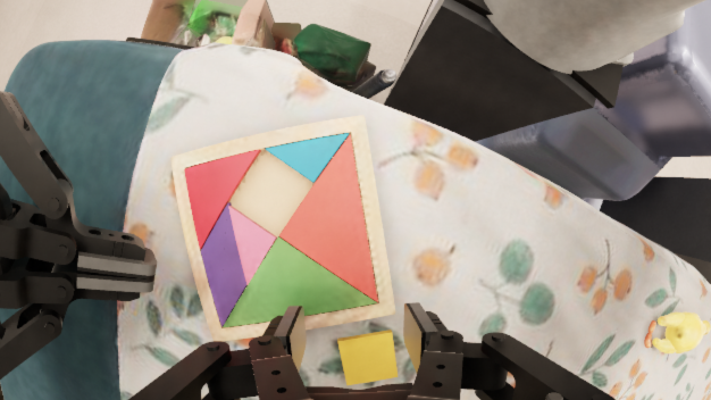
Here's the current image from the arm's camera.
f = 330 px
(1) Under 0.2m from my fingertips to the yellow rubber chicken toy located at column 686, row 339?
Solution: nope
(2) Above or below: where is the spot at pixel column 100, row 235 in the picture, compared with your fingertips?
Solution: In the picture, the spot at pixel column 100, row 235 is above the fingertips.
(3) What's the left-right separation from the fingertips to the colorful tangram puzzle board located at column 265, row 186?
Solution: 5.1cm left.
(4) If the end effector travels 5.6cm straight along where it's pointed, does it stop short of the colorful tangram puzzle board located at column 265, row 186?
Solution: nope
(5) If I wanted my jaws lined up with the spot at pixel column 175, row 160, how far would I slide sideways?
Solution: Should be 10.7cm left.
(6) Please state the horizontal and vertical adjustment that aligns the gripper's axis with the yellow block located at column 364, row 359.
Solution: Move the gripper 0.6cm right and 4.3cm down.
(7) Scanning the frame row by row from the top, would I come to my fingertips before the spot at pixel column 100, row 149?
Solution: Nope.
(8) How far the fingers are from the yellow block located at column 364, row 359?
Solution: The gap is 6.1cm.
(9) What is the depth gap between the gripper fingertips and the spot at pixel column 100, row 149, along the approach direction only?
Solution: 4.3cm from the fingertips.
